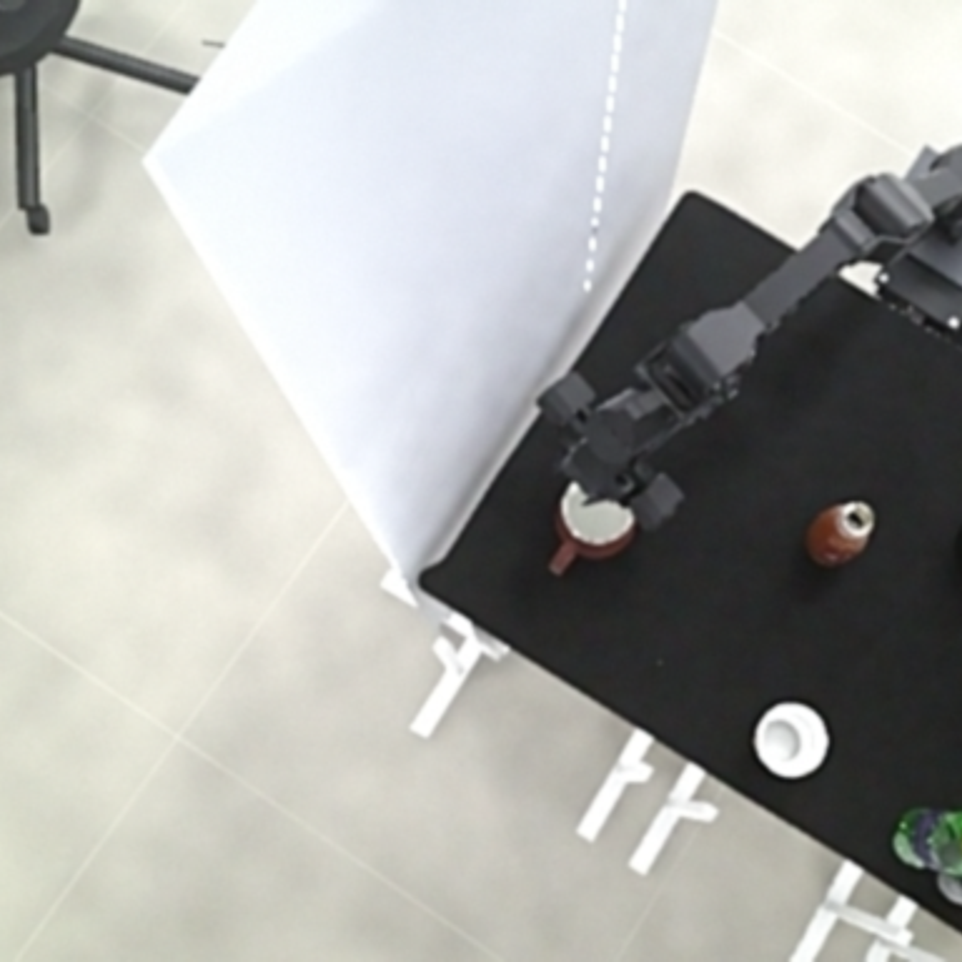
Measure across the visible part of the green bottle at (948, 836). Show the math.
Real span ≈ 5.8 cm
Endpoints: (946, 871), (950, 811)
Span in pixels = sqrt((950 - 946)^2 + (871 - 811)^2) = 60 px
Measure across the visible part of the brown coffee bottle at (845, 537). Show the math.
Real span ≈ 5.8 cm
Endpoints: (822, 513), (859, 551)
Span in pixels = sqrt((859 - 822)^2 + (551 - 513)^2) = 53 px
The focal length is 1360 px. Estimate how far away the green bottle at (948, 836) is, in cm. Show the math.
Depth = focal length * real span / span in pixels = 1360 * 5.8 / 60 = 131.5 cm
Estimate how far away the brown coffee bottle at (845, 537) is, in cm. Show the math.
Depth = focal length * real span / span in pixels = 1360 * 5.8 / 53 = 148.8 cm
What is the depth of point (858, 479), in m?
1.628
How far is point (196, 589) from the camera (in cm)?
230.1
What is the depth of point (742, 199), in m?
2.508
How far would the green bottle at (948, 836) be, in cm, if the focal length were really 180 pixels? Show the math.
Depth = focal length * real span / span in pixels = 180 * 5.8 / 60 = 17.4 cm
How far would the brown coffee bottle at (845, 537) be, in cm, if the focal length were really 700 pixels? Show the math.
Depth = focal length * real span / span in pixels = 700 * 5.8 / 53 = 76.6 cm
